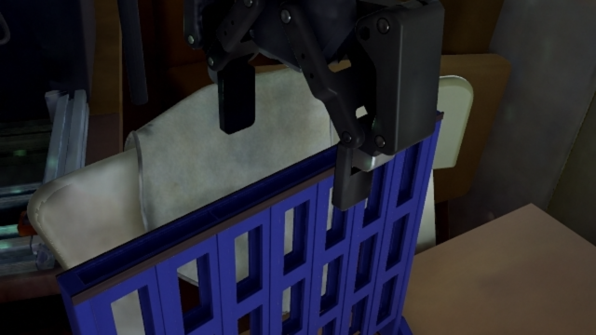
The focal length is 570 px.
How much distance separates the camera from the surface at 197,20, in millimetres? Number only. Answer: 305
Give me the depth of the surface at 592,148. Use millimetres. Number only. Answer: 1367
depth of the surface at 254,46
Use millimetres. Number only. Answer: 302
